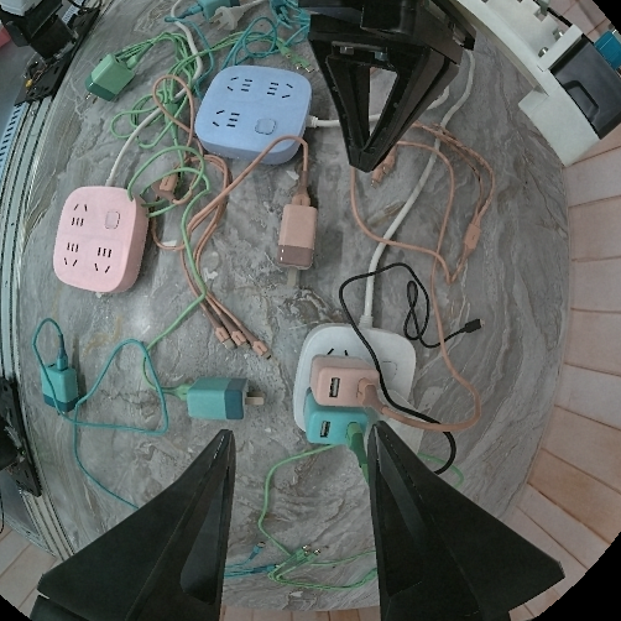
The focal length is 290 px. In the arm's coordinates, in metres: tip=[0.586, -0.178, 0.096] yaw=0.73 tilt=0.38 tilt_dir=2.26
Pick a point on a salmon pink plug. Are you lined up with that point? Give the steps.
Salmon pink plug: at (296, 231)
Going straight down, the gripper lands at: (292, 349)
Offset right in the image ~ 0.005 m
Offset up in the image ~ 0.094 m
Image right, in the arm's axes = (cos(yaw), sin(yaw)) = (cos(0.73), sin(0.73)) = (0.745, 0.667)
Image up, in the arm's axes = (-sin(yaw), cos(yaw)) = (-0.667, 0.745)
Move = offset right * image right + offset up * image up = 0.005 * (0.745, 0.667) + 0.094 * (-0.667, 0.745) = (-0.059, 0.073) m
New position = tip + move = (0.586, -0.178) + (-0.059, 0.073) = (0.527, -0.105) m
Length of the move = sqrt((-0.059)**2 + 0.073**2) = 0.094 m
Lined up (within 0.02 m)? 0.094 >= 0.02, so no
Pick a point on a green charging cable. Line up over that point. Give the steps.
Green charging cable: at (303, 551)
Going straight down, the gripper lands at: (292, 349)
Offset right in the image ~ 0.009 m
Offset up in the image ~ -0.258 m
Image right, in the arm's axes = (cos(yaw), sin(yaw)) = (cos(0.73), sin(0.73)) = (0.745, 0.667)
Image up, in the arm's axes = (-sin(yaw), cos(yaw)) = (-0.667, 0.745)
Move = offset right * image right + offset up * image up = 0.009 * (0.745, 0.667) + (-0.258) * (-0.667, 0.745) = (0.179, -0.186) m
New position = tip + move = (0.586, -0.178) + (0.179, -0.186) = (0.765, -0.364) m
Length of the move = sqrt(0.179**2 + (-0.186)**2) = 0.258 m
Already lined up (within 0.02 m)? 0.258 >= 0.02, so no
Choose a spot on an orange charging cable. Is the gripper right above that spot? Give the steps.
Orange charging cable: at (201, 245)
Going straight down, the gripper lands at: (292, 349)
Offset right in the image ~ -0.078 m
Offset up in the image ~ 0.094 m
Image right, in the arm's axes = (cos(yaw), sin(yaw)) = (cos(0.73), sin(0.73)) = (0.745, 0.667)
Image up, in the arm's axes = (-sin(yaw), cos(yaw)) = (-0.667, 0.745)
Move = offset right * image right + offset up * image up = -0.078 * (0.745, 0.667) + 0.094 * (-0.667, 0.745) = (-0.121, 0.018) m
New position = tip + move = (0.586, -0.178) + (-0.121, 0.018) = (0.465, -0.160) m
Length of the move = sqrt((-0.121)**2 + 0.018**2) = 0.122 m
Lined up (within 0.02 m)? 0.122 >= 0.02, so no
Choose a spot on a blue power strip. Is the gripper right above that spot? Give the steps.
Blue power strip: at (250, 120)
Going straight down, the gripper lands at: (292, 349)
Offset right in the image ~ -0.030 m
Offset up in the image ~ 0.200 m
Image right, in the arm's axes = (cos(yaw), sin(yaw)) = (cos(0.73), sin(0.73)) = (0.745, 0.667)
Image up, in the arm's axes = (-sin(yaw), cos(yaw)) = (-0.667, 0.745)
Move = offset right * image right + offset up * image up = -0.030 * (0.745, 0.667) + 0.200 * (-0.667, 0.745) = (-0.156, 0.129) m
New position = tip + move = (0.586, -0.178) + (-0.156, 0.129) = (0.430, -0.049) m
Length of the move = sqrt((-0.156)**2 + 0.129**2) = 0.202 m
Lined up (within 0.02 m)? 0.202 >= 0.02, so no
